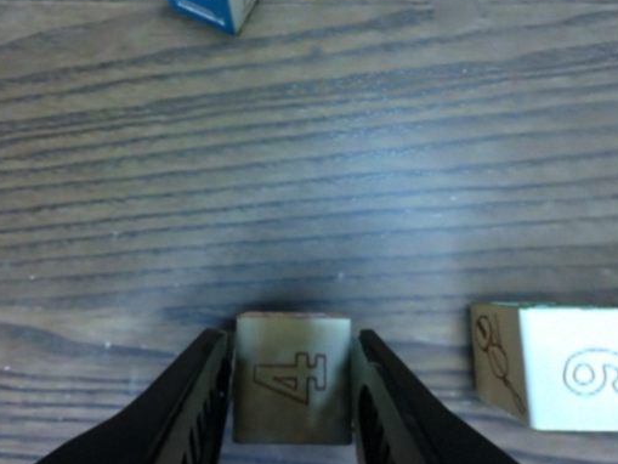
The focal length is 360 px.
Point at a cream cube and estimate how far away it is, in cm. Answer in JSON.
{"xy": [316, 397], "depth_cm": 8.9}
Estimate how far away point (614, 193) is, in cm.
13.2
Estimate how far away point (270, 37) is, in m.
0.14
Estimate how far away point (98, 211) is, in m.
0.13
